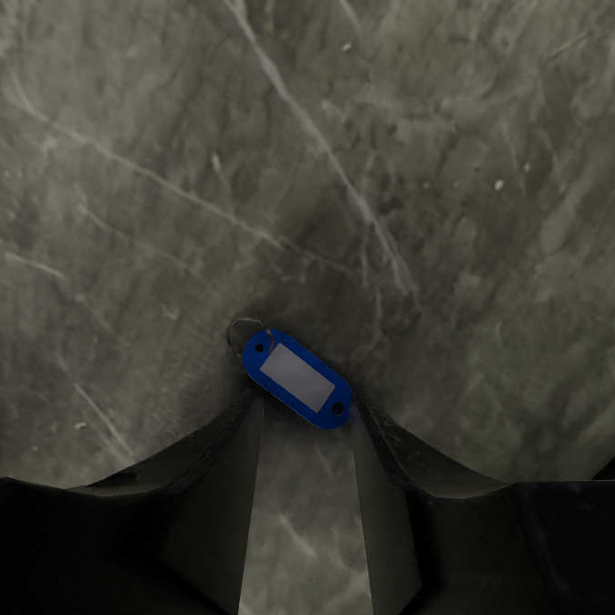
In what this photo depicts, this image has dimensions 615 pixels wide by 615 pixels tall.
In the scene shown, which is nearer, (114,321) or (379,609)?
(379,609)

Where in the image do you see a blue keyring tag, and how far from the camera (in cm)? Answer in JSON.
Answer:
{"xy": [300, 376], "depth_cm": 15.3}

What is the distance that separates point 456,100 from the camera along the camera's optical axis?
0.462 feet

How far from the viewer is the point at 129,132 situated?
144 millimetres

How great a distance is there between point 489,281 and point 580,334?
45 mm

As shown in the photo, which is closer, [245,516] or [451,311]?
[245,516]

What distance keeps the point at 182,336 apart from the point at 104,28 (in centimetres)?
10.0

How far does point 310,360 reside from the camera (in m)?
0.154

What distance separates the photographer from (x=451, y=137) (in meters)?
0.143

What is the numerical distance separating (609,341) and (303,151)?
0.140 meters

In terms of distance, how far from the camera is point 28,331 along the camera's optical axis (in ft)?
0.515

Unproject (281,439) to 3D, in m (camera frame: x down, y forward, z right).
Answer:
(0.056, 0.164, -0.010)

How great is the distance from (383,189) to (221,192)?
2.23 inches

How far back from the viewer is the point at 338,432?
16.4 cm

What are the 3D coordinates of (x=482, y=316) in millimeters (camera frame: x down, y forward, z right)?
(4, 154, 68)

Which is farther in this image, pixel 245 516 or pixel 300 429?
pixel 300 429

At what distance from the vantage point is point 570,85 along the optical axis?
0.139m

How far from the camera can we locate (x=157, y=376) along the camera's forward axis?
0.524 ft
